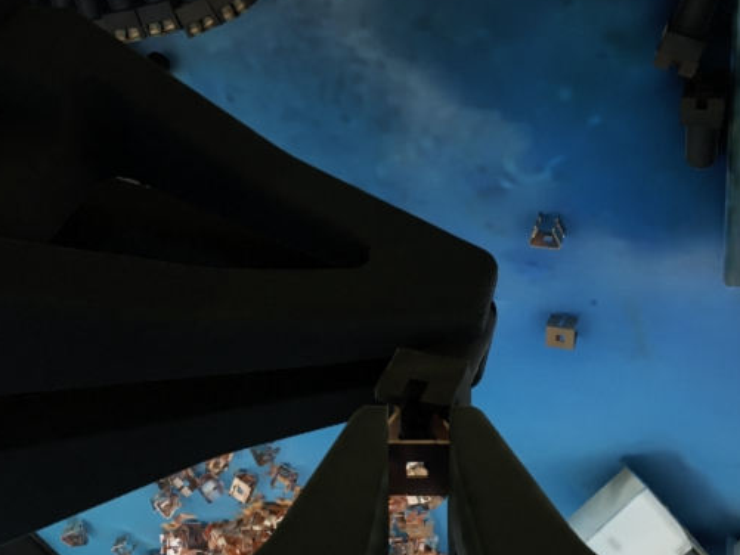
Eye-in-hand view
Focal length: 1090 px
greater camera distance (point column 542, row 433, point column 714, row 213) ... point column 542, row 433
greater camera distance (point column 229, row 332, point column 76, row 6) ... point column 76, row 6
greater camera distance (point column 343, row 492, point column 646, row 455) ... point column 646, row 455
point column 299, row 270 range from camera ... 13 cm
